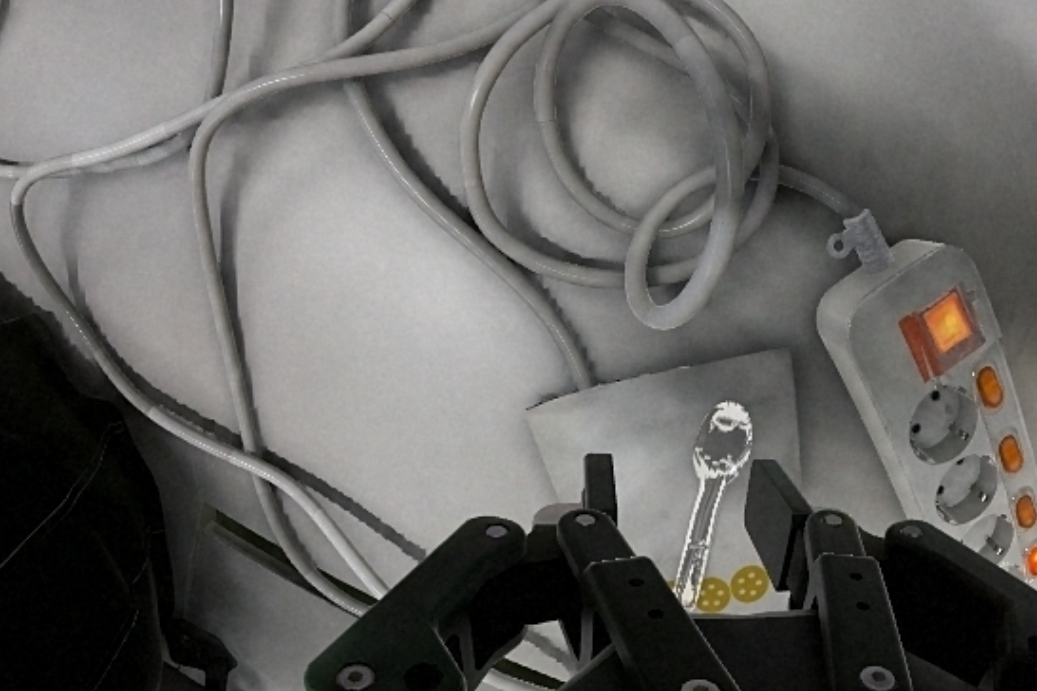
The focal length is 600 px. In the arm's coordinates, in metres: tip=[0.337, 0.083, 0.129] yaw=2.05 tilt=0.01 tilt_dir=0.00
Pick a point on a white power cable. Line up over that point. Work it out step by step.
White power cable: at (202, 120)
Spot straight below the gripper: (647, 383)
Offset right in the image ≈ -0.193 m
Offset up in the image ≈ 0.123 m
Image right, in the arm's axes = (cos(yaw), sin(yaw)) = (cos(2.05), sin(2.05)) = (-0.461, 0.887)
Image up, in the arm's axes = (-sin(yaw), cos(yaw)) = (-0.887, -0.461)
Move = offset right × image right + offset up × image up = -0.193 × (-0.461, 0.887) + 0.123 × (-0.887, -0.461) = (-0.020, -0.228) m
Target = tip + move = (0.337, 0.083) + (-0.020, -0.228) = (0.317, -0.145) m
Distance to move = √((-0.020)² + (-0.228)²) = 0.229 m
Lined up already (within 0.02 m)? 0.229 ≥ 0.02, so no
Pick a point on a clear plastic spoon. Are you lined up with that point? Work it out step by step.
Clear plastic spoon: at (713, 447)
Spot straight below the gripper: (647, 383)
Offset right in the image ≈ 0.032 m
Offset up in the image ≈ -0.028 m
Image right, in the arm's axes = (cos(yaw), sin(yaw)) = (cos(2.05), sin(2.05)) = (-0.461, 0.887)
Image up, in the arm's axes = (-sin(yaw), cos(yaw)) = (-0.887, -0.461)
Move = offset right × image right + offset up × image up = 0.032 × (-0.461, 0.887) + (-0.028) × (-0.887, -0.461) = (0.010, 0.041) m
Target = tip + move = (0.337, 0.083) + (0.010, 0.041) = (0.347, 0.124) m
Distance to move = √(0.010² + 0.041²) = 0.042 m
Lined up (within 0.02 m)? 0.042 ≥ 0.02, so no
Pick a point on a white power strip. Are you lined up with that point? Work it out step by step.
White power strip: at (914, 357)
Spot straight below the gripper: (647, 383)
Offset right in the image ≈ 0.112 m
Offset up in the image ≈ 0.025 m
Image right, in the arm's axes = (cos(yaw), sin(yaw)) = (cos(2.05), sin(2.05)) = (-0.461, 0.887)
Image up, in the arm's axes = (-sin(yaw), cos(yaw)) = (-0.887, -0.461)
Move = offset right × image right + offset up × image up = 0.112 × (-0.461, 0.887) + 0.025 × (-0.887, -0.461) = (-0.074, 0.088) m
Target = tip + move = (0.337, 0.083) + (-0.074, 0.088) = (0.263, 0.171) m
Distance to move = √((-0.074)² + 0.088²) = 0.115 m
Lined up (within 0.02 m)? 0.115 ≥ 0.02, so no
